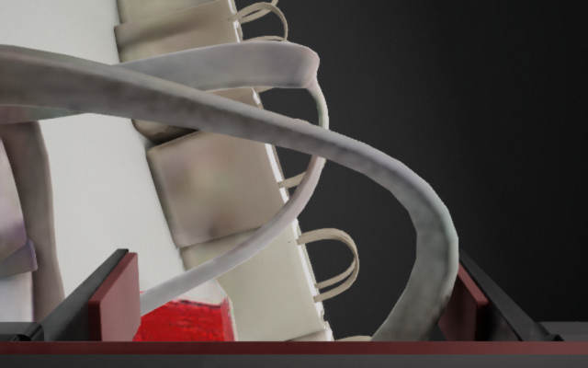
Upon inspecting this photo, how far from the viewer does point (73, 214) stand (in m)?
1.145

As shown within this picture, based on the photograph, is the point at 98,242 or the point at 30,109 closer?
the point at 30,109

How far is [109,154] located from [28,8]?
13.22 inches

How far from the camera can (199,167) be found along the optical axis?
66.06 inches

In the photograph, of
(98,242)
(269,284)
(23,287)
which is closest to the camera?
(23,287)

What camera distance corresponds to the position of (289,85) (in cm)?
30.8

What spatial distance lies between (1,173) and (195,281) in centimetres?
12.2

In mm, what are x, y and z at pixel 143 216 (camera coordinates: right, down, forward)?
(-336, 73, 1526)

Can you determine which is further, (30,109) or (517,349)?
(30,109)

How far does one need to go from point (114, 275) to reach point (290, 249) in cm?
150.6

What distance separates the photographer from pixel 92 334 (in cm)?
16.8

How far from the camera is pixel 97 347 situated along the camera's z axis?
12.0cm

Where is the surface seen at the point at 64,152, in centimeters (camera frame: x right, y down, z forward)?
(-40.0, -5.5, 119.1)

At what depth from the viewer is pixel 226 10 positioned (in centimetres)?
173.6

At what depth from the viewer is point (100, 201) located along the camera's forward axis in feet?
4.232

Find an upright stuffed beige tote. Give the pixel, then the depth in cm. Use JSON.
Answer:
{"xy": [37, 261], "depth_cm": 36.4}

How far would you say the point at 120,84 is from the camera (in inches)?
6.34

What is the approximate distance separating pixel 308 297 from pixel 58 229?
760 millimetres
